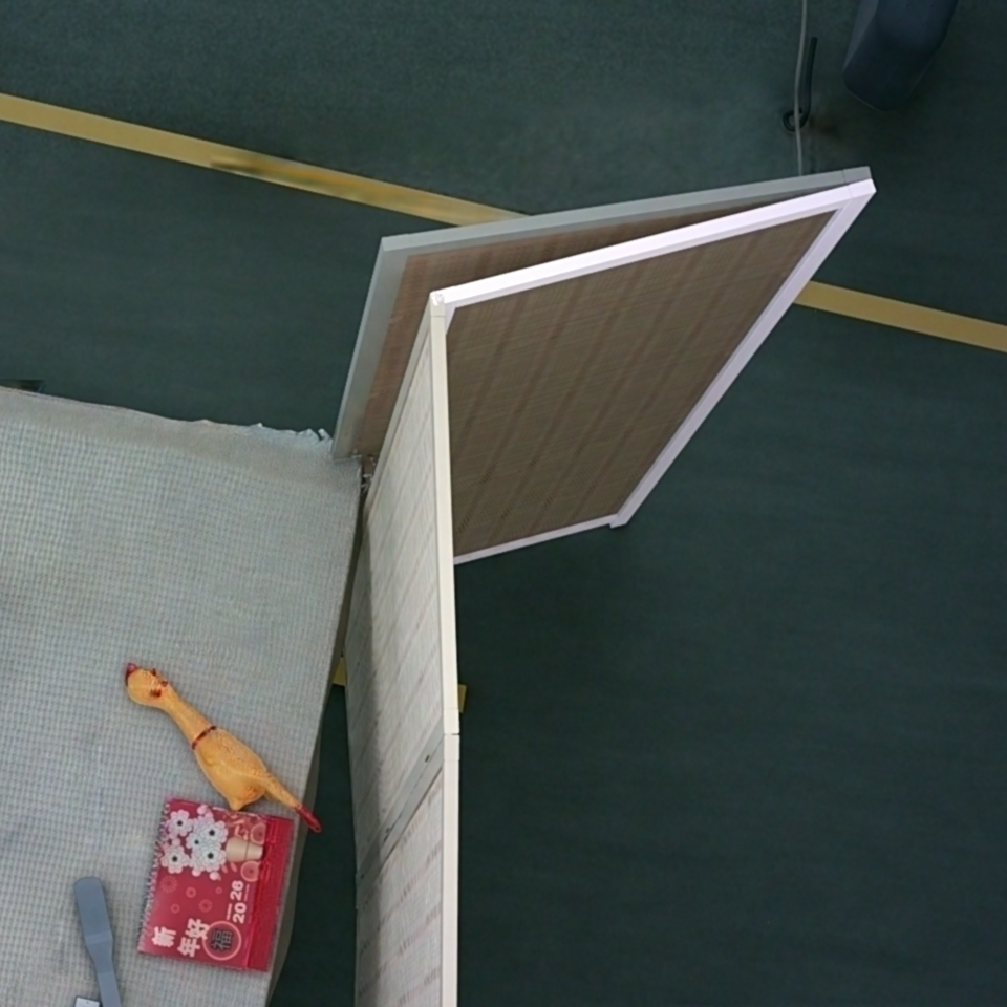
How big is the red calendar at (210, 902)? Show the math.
Actual size ≈ 21.0 cm
Opposite edges: (200, 961), (227, 808)
Size in pixels = √((227 − 200)² + (961 − 808)²) = 155 px
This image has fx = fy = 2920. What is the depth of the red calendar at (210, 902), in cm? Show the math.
Depth = focal length × actual size / size in pixels = 2920 × 21.0 / 155 = 395.6 cm
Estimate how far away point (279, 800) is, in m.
3.992
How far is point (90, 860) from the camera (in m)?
3.984
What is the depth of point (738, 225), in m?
3.153
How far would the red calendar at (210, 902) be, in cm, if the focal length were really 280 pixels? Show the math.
Depth = focal length × actual size / size in pixels = 280 × 21.0 / 155 = 37.9 cm
